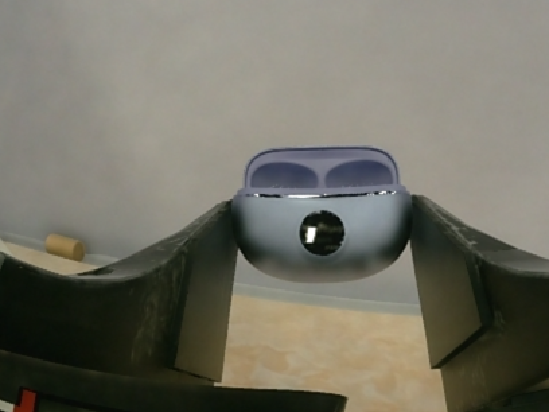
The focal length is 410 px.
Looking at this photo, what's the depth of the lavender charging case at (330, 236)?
About 132 mm
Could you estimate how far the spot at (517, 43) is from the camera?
About 291 mm
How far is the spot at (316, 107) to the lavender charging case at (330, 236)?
About 248 mm
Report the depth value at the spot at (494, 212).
About 367 mm
